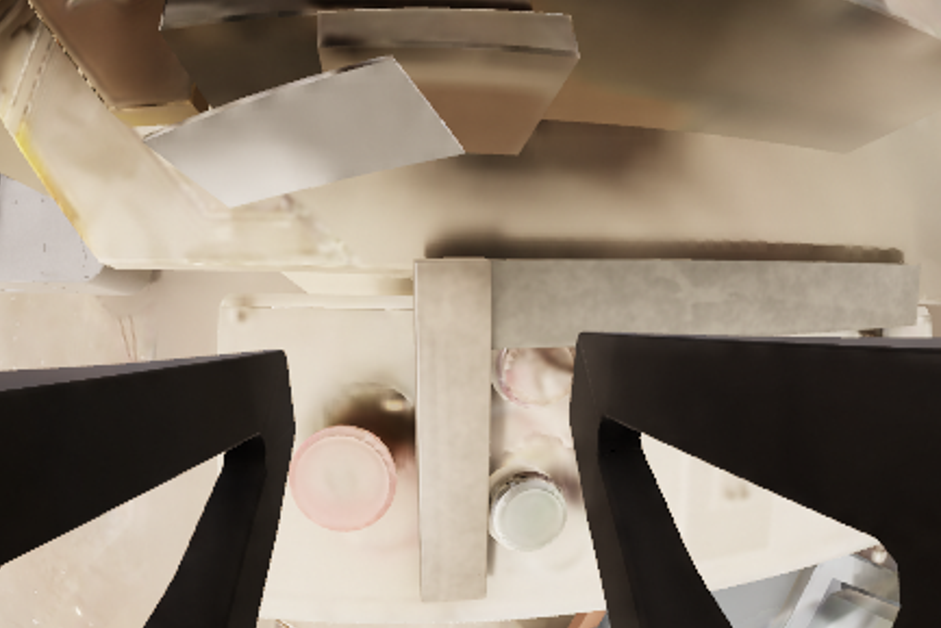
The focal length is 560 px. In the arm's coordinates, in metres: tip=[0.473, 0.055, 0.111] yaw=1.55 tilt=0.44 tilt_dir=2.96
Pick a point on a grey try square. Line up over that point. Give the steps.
Grey try square: pixel (805, 303)
Where the gripper would land: (407, 368)
Error right in the picture ≈ 0.156 m
Error up in the picture ≈ 0.022 m
Picture right, in the arm's axes = (cos(yaw), sin(yaw)) = (cos(1.55), sin(1.55)) = (0.021, 1.000)
Picture up, in the arm's axes = (-sin(yaw), cos(yaw)) = (-1.000, 0.021)
Move = error right × picture right + error up × picture up = 0.156 × (0.021, 1.000) + 0.022 × (-1.000, 0.021) = (-0.019, 0.156) m
New position = tip + move = (0.473, 0.055) + (-0.019, 0.156) = (0.454, 0.211) m
Length of the move = √((-0.019)² + 0.156²) = 0.157 m
Lined up before moving (within 0.02 m)? 0.157 ≥ 0.02, so no
